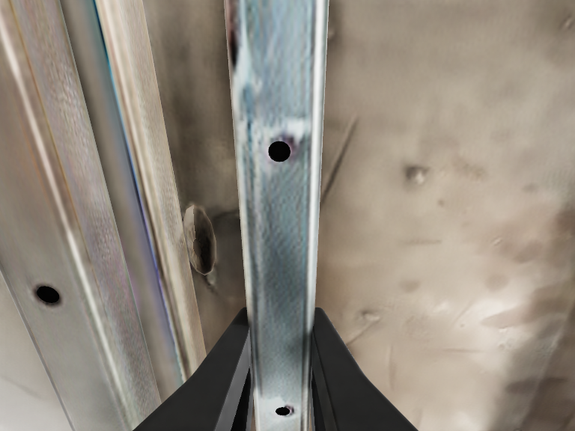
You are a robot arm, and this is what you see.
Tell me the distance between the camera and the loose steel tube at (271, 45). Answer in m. 0.062
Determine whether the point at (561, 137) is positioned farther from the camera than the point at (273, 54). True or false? true
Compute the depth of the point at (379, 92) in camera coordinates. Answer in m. 0.090
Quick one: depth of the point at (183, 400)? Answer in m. 0.067
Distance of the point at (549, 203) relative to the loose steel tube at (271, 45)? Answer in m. 0.082
